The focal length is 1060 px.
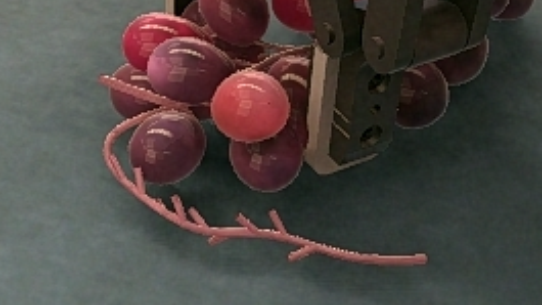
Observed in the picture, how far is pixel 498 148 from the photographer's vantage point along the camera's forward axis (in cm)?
31.8

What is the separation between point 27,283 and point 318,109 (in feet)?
0.275

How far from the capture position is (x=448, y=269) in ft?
0.906

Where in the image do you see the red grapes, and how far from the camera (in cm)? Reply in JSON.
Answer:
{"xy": [185, 78], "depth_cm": 27.7}

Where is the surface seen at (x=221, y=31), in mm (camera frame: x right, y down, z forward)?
(-14, -34, 300)

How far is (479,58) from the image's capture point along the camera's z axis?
0.300 metres

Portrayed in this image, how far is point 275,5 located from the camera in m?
0.325

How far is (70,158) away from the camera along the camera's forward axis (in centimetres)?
29.7

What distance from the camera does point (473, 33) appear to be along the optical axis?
240 millimetres

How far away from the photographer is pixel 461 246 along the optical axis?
28.3 cm

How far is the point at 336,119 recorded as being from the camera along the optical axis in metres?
0.269

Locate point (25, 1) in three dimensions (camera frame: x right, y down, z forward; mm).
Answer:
(-85, -53, 363)
